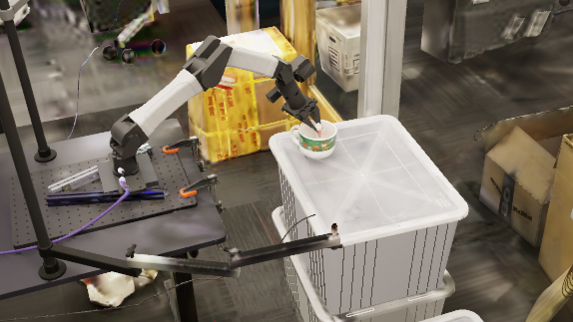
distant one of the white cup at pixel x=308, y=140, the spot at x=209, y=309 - The spot at x=209, y=309.
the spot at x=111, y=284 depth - 2.68 m.
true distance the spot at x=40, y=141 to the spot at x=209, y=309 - 0.91 m.
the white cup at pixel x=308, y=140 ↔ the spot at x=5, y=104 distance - 1.00 m.
